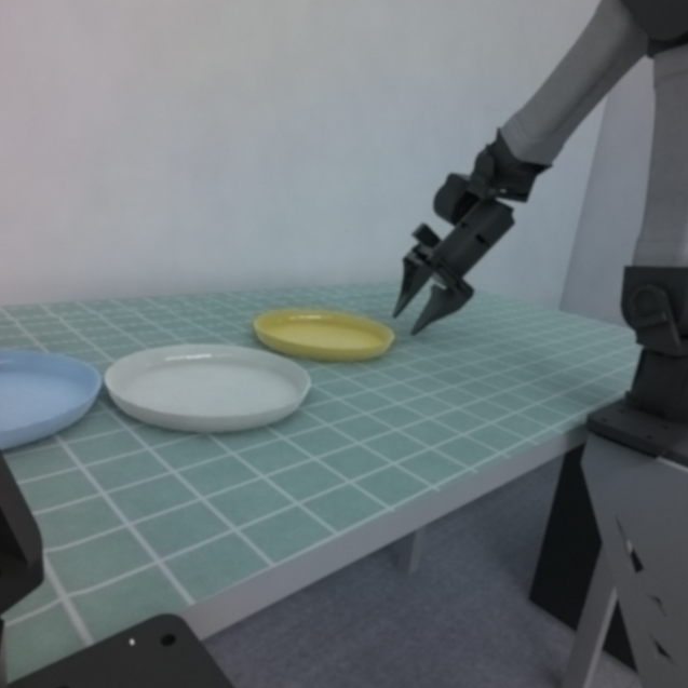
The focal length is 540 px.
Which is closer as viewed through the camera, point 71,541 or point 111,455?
point 71,541

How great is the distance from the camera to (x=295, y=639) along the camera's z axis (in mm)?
1151

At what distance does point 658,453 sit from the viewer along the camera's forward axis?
46.1 centimetres

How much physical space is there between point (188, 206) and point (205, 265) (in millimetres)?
98

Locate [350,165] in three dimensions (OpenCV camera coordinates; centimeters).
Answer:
(1.2, -34.2, 104.1)

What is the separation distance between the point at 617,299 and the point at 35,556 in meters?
2.495

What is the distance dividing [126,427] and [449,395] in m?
0.318

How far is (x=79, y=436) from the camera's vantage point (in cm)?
40.4

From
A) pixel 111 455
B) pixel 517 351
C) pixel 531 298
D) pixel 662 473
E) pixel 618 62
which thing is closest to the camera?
pixel 111 455

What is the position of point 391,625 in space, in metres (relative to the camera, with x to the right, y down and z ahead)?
(0.107, 0.633, 1.217)

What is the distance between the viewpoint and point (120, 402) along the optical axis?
1.428 ft

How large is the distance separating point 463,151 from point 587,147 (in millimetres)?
640

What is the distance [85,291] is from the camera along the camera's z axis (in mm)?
771

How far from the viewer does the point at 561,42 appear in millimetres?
1413

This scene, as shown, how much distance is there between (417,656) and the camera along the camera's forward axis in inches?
45.11

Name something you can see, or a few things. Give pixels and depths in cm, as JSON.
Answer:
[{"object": "yellow plate", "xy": [342, 334], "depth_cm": 74.3}, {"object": "white plate", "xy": [145, 377], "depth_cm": 52.0}]

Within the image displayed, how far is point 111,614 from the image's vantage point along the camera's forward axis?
251mm

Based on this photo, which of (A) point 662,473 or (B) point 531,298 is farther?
(B) point 531,298
